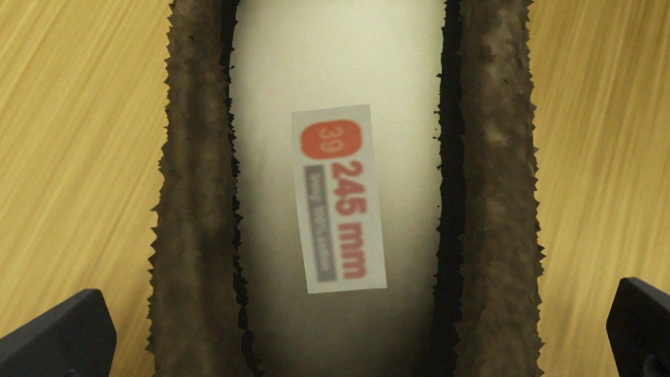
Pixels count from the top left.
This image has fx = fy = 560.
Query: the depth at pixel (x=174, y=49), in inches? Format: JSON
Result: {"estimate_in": 4.7}
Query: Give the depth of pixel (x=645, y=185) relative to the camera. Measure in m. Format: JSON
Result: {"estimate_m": 0.163}
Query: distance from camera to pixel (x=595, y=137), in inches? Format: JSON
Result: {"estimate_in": 6.6}
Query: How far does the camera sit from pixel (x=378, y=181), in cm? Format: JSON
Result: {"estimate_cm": 12.9}
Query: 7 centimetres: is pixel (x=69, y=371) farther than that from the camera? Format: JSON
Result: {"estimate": true}
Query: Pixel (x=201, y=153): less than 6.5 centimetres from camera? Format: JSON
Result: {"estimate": false}
